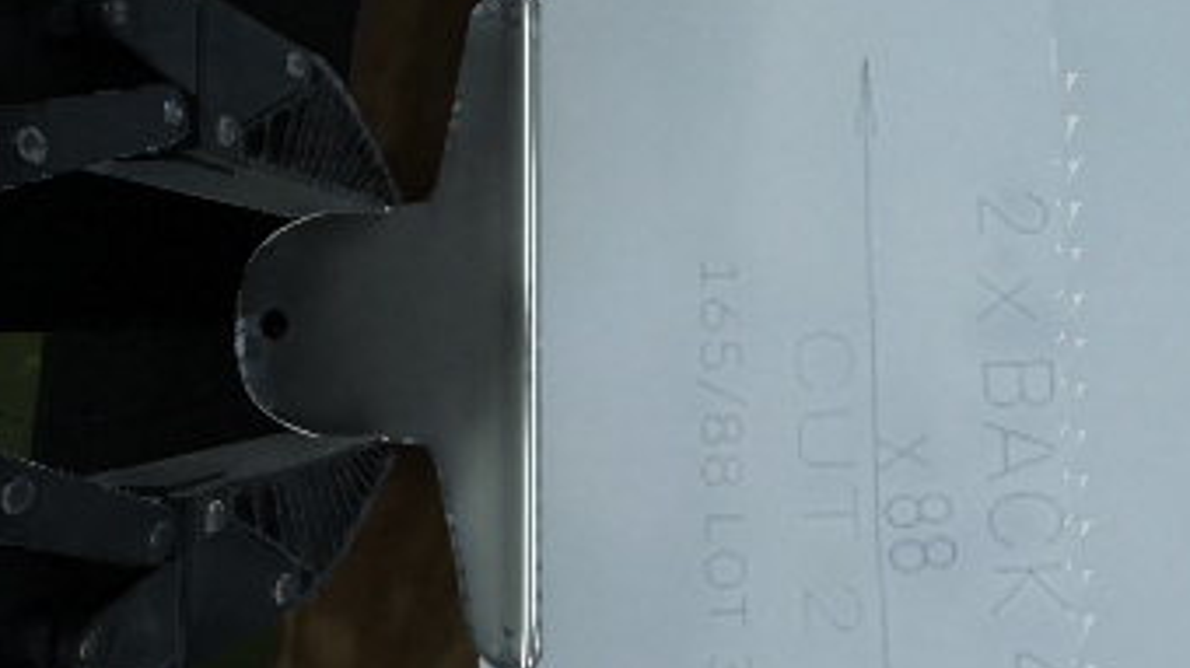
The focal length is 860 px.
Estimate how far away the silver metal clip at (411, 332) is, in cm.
18.2
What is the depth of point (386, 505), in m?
0.215
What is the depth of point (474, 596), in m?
0.175
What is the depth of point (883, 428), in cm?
18.7
